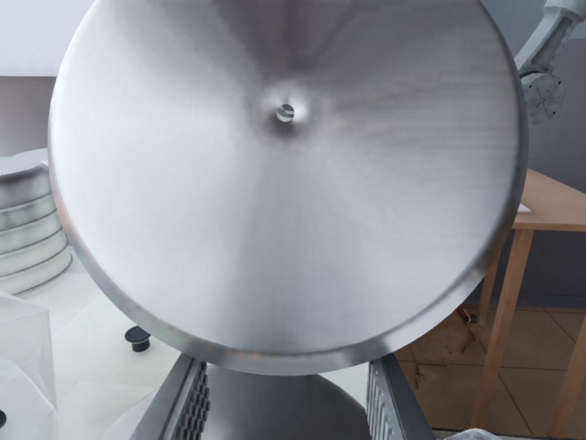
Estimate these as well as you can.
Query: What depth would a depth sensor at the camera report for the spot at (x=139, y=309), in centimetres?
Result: Roughly 10.2 cm.
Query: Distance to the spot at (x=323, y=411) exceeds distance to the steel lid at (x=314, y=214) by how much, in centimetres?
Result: My estimate is 8.6 cm.
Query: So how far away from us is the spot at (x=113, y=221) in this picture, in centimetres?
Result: The camera is 10.4 cm from the spot at (x=113, y=221).
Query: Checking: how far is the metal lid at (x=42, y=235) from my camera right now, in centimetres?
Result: It's about 45.5 cm away.
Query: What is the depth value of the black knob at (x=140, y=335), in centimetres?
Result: Roughly 35.0 cm from the viewpoint.
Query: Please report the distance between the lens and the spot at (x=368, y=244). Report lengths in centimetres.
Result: The camera is 10.1 cm from the spot at (x=368, y=244).
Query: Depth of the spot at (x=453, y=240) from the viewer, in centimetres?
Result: 10.0 cm from the camera.
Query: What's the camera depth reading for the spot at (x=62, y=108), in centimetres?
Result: About 10.8 cm.
